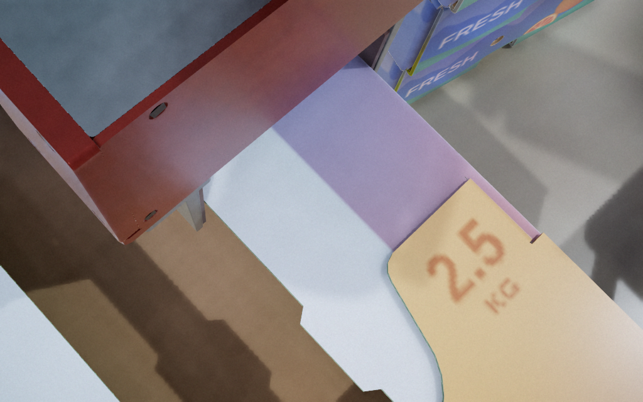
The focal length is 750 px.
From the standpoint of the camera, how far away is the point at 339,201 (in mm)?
296

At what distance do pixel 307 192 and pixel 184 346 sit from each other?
0.114 meters

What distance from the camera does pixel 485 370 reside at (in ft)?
0.916

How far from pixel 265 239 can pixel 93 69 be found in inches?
6.23

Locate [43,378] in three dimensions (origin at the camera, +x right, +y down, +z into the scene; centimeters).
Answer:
(-9.9, 6.3, 26.7)

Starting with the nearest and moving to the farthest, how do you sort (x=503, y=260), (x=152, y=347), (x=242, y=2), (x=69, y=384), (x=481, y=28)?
(x=242, y=2), (x=69, y=384), (x=503, y=260), (x=152, y=347), (x=481, y=28)

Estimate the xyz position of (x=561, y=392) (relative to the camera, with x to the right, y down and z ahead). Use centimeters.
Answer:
(8.9, 7.1, 28.0)

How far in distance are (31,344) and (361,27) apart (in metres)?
0.166

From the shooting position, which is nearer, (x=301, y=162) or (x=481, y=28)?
(x=301, y=162)

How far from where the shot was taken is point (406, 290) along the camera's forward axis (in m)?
0.285

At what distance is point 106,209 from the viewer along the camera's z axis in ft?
0.537

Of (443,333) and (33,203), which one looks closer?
(443,333)

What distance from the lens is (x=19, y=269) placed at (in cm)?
36.2

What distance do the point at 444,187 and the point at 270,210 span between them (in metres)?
0.071

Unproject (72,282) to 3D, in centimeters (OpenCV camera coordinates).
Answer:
(-12.0, 3.9, 36.3)

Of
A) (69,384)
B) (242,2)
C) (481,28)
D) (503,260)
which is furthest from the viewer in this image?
(481,28)

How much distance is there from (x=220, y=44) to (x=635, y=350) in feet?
0.720

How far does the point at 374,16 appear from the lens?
203 mm

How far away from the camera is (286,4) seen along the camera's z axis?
14.6cm

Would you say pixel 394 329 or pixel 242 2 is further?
pixel 394 329

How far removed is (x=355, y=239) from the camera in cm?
29.2

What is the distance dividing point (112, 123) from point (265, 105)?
0.063m

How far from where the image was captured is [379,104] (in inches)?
12.17
